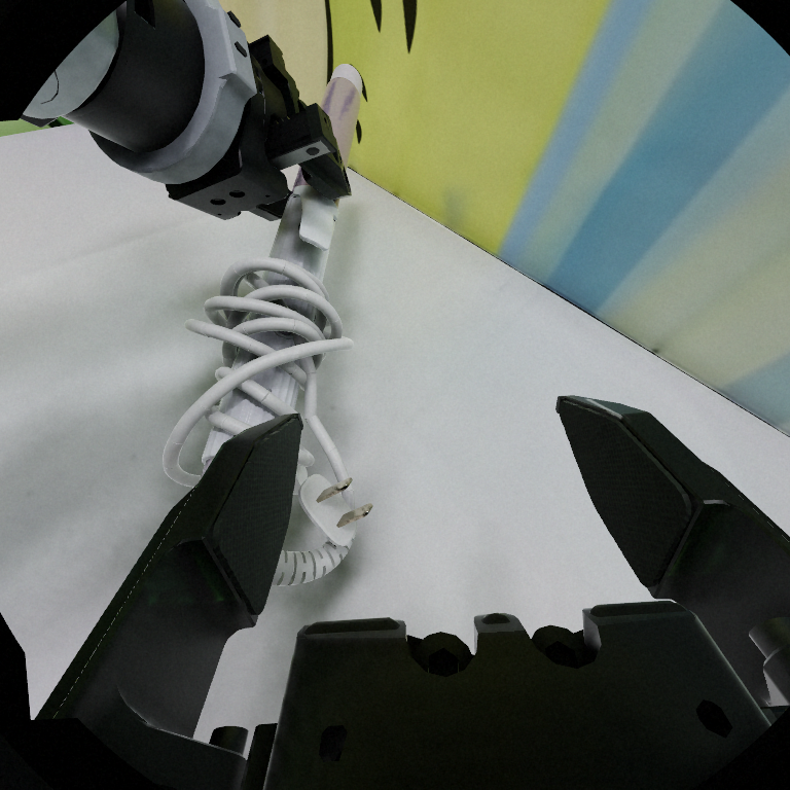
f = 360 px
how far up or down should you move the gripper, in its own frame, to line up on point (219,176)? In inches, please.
up 2.5 in
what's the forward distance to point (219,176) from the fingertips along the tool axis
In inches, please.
2.6 in
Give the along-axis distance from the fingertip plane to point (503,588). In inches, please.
0.9 in
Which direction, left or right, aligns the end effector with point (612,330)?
right
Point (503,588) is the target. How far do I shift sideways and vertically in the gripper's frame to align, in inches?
right 1.9 in / down 5.5 in
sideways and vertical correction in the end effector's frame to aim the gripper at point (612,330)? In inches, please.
right 8.0 in / down 2.6 in
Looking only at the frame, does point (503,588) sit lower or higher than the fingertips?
lower
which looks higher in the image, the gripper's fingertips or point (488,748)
the gripper's fingertips
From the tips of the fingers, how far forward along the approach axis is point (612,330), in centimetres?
23.7 cm
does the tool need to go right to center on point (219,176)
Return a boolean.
false
